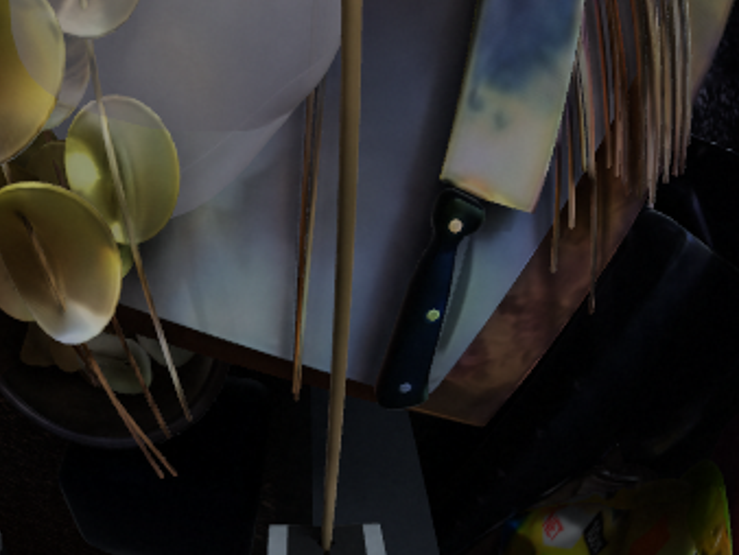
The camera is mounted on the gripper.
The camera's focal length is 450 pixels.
Let me know the depth of the kitchen knife @ [545, 25]. Measure in meters. Just the number.
0.142
In the actual world, the point at [440, 81] is how far from the wooden skewer @ [350, 167] (meters)? Just the number.
0.115
Work out how far the wooden skewer @ [350, 167] is from the camera's viewpoint. Measure in meters. Just the number.
0.061
Depth of the point at [385, 178] from the viewer (meters)? Just the number.
0.172
What's the depth to the point at [436, 470] (meters)? Just the number.
0.666
What's the z-distance of the point at [385, 79] from the camera (meters)? Just the number.
0.153
Report the depth value at the point at [320, 123]. Measure in meters. Just the number.
0.156
